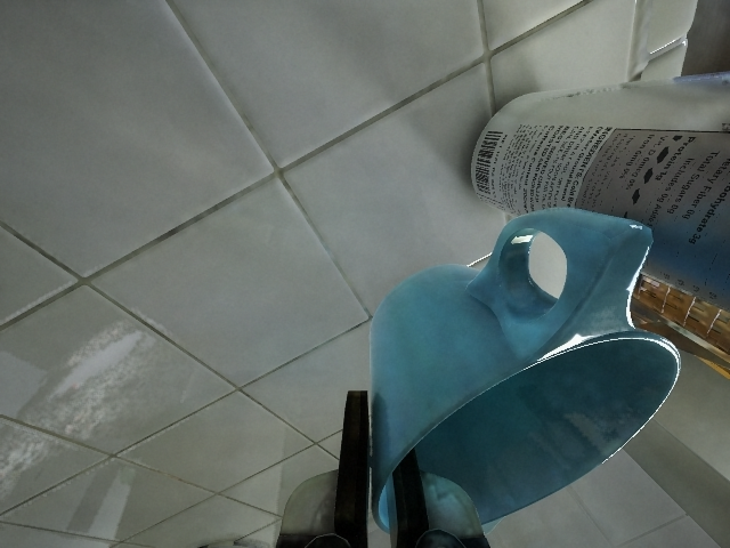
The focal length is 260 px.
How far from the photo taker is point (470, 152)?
141 mm

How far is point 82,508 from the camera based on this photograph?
219 mm

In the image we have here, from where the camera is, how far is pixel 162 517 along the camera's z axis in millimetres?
255

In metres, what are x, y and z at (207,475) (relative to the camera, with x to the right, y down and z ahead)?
(-0.145, 0.184, 0.236)

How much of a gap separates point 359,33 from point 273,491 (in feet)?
1.27

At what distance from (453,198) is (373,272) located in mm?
66

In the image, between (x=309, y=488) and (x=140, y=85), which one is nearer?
(x=309, y=488)

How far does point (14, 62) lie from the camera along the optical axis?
0.09 m

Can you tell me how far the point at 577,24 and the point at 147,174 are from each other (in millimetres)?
210

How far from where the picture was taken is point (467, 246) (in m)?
0.17

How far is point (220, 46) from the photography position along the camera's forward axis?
0.10m

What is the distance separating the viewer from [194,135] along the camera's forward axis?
0.11 m

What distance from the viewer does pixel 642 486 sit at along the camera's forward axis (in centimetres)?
30.8

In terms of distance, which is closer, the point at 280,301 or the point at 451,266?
the point at 451,266

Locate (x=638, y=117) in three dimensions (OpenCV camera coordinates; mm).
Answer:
(78, -45, 74)

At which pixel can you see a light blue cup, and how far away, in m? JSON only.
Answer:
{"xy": [530, 393], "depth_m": 0.119}

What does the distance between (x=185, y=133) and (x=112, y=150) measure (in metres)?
0.03

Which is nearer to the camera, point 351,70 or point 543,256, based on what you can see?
point 351,70
